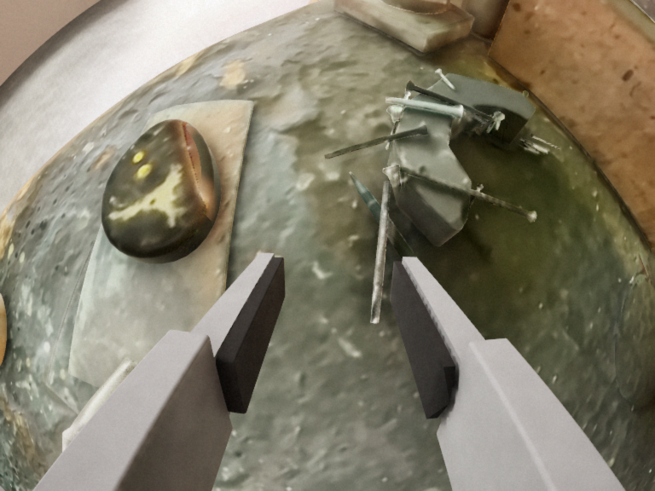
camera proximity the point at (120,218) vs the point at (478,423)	the point at (478,423)
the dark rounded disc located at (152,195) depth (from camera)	13cm
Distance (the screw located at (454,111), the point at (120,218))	17cm
